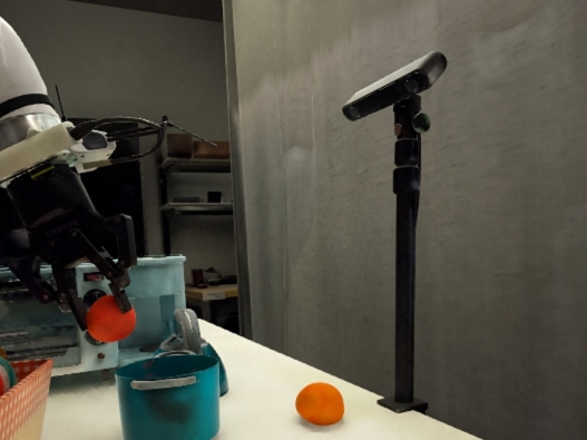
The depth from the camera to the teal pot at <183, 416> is 490 mm.
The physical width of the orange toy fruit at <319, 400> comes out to 57 mm.
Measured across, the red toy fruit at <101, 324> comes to 52 mm.
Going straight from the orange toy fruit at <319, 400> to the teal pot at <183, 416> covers 153 mm.
